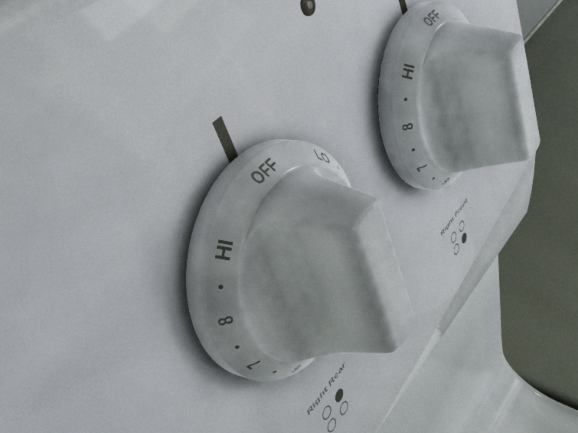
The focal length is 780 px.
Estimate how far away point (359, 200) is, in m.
0.15
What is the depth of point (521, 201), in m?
0.31
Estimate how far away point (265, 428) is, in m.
0.18
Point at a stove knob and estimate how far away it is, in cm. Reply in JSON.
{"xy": [304, 245], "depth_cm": 15.2}
